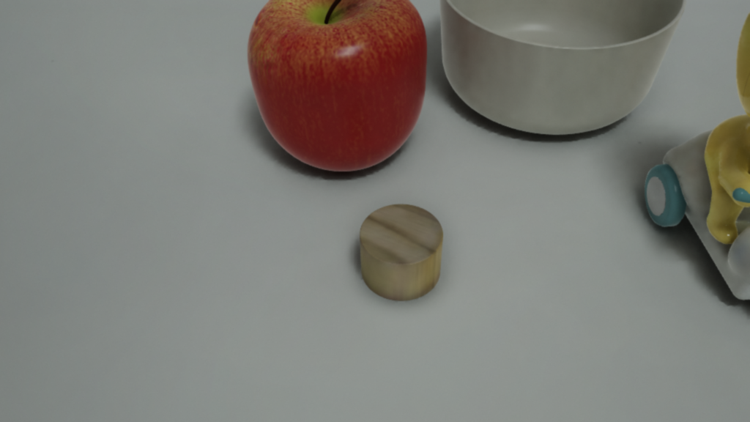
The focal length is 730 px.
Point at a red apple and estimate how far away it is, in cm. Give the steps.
Location: (329, 113)
Endpoints: (251, 85), (425, 85)
Span in the image = 425 - 251 = 174 px
True span ≈ 7.2 cm
Depth = focal length × true span / span in the image = 730 × 7.2 / 174 = 30.2 cm
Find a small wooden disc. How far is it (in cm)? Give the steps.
Location: (416, 234)
Endpoints: (401, 204), (401, 301)
Span in the image = 301 - 204 = 97 px
True span ≈ 3.7 cm
Depth = focal length × true span / span in the image = 730 × 3.7 / 97 = 27.8 cm
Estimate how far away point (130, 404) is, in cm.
24.8
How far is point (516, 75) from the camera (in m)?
0.312
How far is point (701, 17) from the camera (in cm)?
41.9
